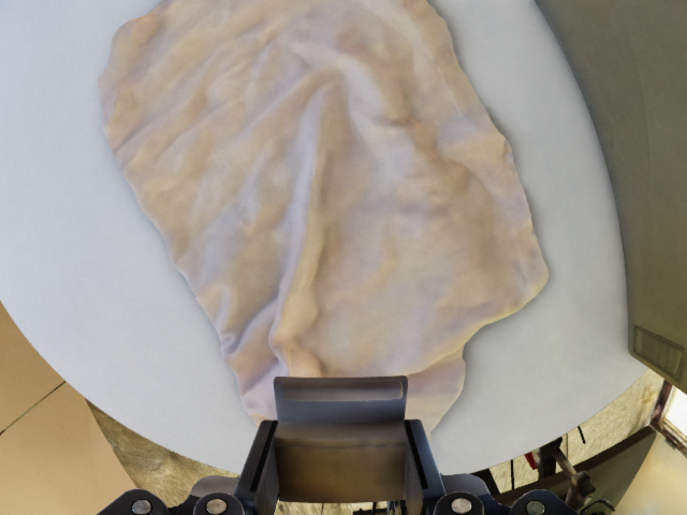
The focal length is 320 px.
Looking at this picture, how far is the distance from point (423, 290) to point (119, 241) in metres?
0.250

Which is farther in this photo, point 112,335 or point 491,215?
point 112,335

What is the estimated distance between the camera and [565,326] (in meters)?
0.234

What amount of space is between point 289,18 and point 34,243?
13.17 inches

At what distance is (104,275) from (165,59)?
0.629 ft

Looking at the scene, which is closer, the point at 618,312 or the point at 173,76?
the point at 173,76

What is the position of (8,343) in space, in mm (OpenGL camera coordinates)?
(-1347, -347, -718)

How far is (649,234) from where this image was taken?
179mm

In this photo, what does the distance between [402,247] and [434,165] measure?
5.8 cm

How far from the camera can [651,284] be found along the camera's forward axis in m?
0.190

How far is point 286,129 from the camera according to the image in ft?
0.661

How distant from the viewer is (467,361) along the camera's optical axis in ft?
0.787

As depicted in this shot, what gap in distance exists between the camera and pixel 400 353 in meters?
0.223

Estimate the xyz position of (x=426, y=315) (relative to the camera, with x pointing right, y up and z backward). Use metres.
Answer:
(0.059, -0.041, -0.216)

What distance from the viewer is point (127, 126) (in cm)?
19.3

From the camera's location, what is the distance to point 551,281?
0.226 metres

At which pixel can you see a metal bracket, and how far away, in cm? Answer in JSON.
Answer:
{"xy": [322, 454], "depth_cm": 8.5}

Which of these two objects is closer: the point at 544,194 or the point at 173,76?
the point at 173,76
